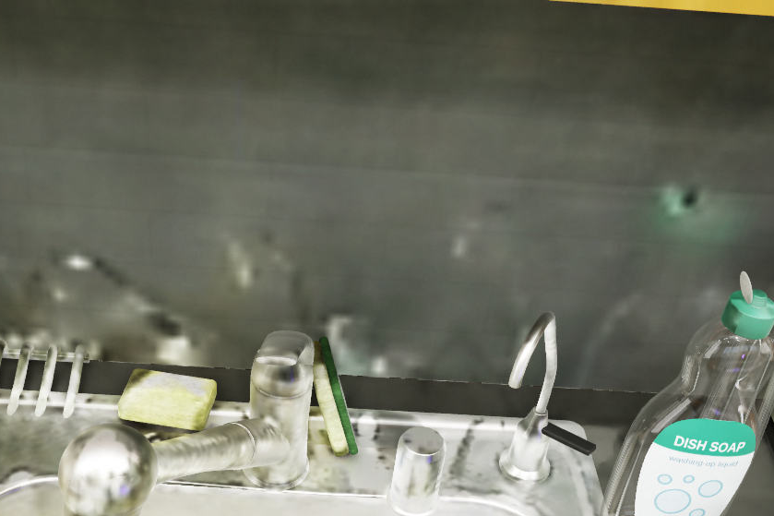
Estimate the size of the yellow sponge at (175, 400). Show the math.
Physical size ≈ 7.8 cm
Endpoints: (122, 392), (212, 406)
Size in pixels = √((212 - 122)² + (406 - 392)²) = 91 px
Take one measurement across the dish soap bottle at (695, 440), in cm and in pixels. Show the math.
Physical size ≈ 8.9 cm
Endpoints: (639, 412), (749, 468)
Size in pixels = √((749 - 639)² + (468 - 412)²) = 123 px
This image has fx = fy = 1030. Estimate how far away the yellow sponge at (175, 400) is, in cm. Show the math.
Depth = focal length · physical size / size in pixels = 1030 · 7.8 / 91 = 88.3 cm
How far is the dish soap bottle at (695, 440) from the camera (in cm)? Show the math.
Depth = focal length · physical size / size in pixels = 1030 · 8.9 / 123 = 74.5 cm
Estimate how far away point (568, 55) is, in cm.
76.8
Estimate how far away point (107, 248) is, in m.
0.874
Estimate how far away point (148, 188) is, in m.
0.839
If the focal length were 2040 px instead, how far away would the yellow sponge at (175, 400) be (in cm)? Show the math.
Depth = focal length · physical size / size in pixels = 2040 · 7.8 / 91 = 174.9 cm
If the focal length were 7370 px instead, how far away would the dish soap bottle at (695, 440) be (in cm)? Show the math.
Depth = focal length · physical size / size in pixels = 7370 · 8.9 / 123 = 533.3 cm
